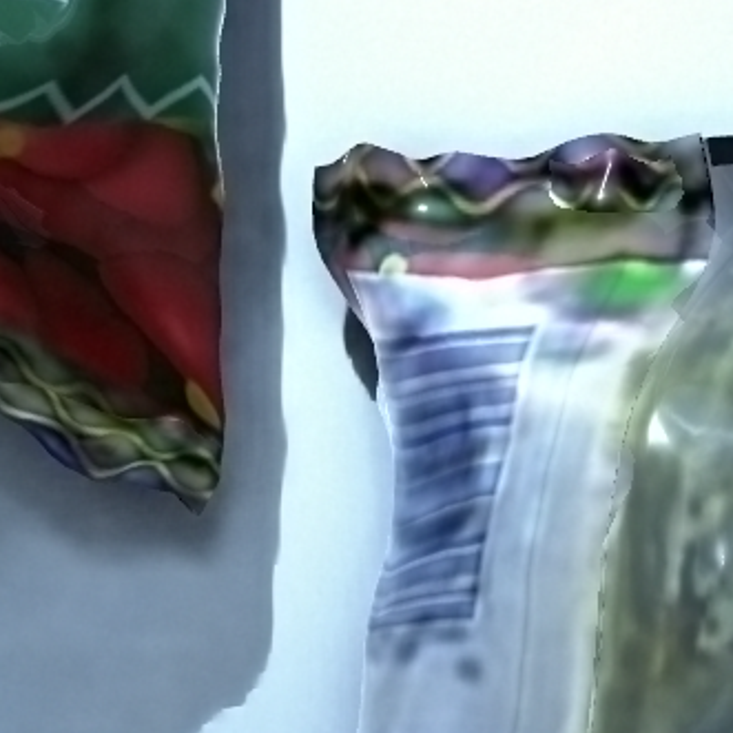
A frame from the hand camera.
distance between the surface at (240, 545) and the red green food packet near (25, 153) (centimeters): 5
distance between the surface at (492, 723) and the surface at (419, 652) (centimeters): 1
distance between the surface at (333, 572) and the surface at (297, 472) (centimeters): 1
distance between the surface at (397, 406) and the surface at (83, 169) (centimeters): 4
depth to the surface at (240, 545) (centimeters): 22
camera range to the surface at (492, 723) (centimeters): 17
